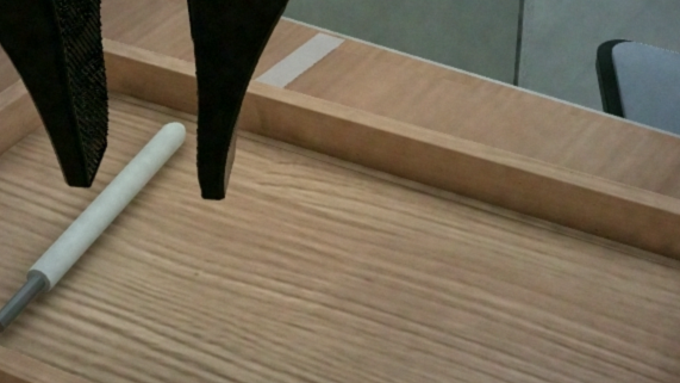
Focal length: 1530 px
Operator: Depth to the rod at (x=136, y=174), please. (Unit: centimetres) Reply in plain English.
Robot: Close to 47 cm.
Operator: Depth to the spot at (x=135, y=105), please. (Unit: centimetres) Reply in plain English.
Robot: Close to 52 cm.
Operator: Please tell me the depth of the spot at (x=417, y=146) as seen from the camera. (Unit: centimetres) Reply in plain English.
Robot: Roughly 48 cm from the viewpoint.
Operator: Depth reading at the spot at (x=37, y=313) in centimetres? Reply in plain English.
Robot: 43 cm from the camera.
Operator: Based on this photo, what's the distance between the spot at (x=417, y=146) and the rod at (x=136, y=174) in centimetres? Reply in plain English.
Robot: 9 cm or so.
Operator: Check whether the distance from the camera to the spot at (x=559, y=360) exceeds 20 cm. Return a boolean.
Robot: True
